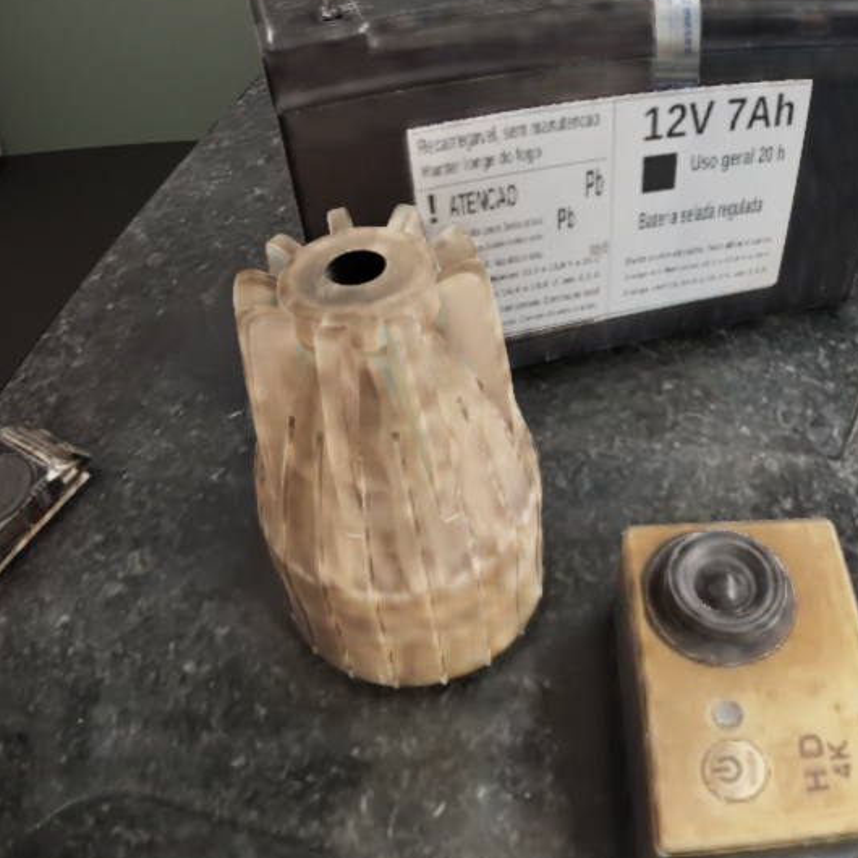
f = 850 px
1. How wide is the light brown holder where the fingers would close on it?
46 mm wide.
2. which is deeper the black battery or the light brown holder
The black battery sits farther back.
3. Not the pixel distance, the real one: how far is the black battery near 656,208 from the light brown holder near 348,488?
They're about 112 mm apart.
